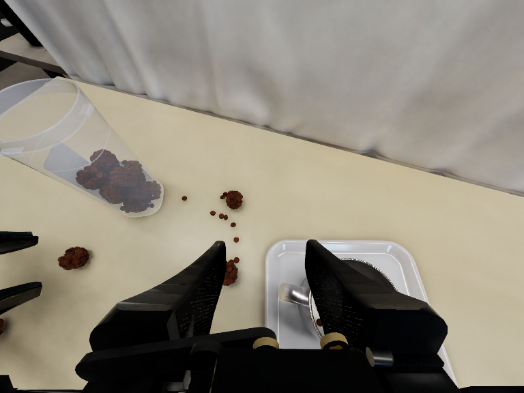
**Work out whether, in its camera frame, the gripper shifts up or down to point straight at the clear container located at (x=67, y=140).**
up

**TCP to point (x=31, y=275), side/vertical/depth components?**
left 314 mm, down 105 mm, forward 97 mm

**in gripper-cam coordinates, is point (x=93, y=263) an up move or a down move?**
down

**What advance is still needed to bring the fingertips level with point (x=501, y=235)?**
133 mm

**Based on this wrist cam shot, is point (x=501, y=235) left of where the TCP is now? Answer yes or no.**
no

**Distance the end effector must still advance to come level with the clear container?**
52 mm

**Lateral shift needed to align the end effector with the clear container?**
left 163 mm

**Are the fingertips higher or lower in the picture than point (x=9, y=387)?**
higher

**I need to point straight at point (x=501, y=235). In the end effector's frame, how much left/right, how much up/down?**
right 347 mm, down 63 mm

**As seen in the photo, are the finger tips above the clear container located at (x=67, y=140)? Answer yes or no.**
no

